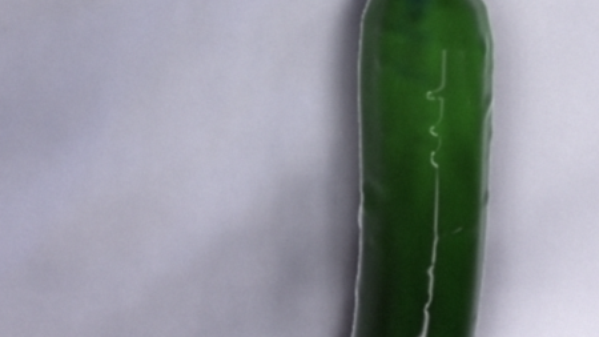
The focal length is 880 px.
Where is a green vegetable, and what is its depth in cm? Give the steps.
Location: (433, 76)
Edge pixels: (359, 223), (485, 240)
Size in the image = sqrt((485 - 359)^2 + (240 - 223)^2) = 127 px
Real size: about 2.6 cm
Distance = focal length * real size / size in the image = 880 * 2.6 / 127 = 18.0 cm
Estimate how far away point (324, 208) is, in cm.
20.3
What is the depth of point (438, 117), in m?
0.177
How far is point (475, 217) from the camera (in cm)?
17.9
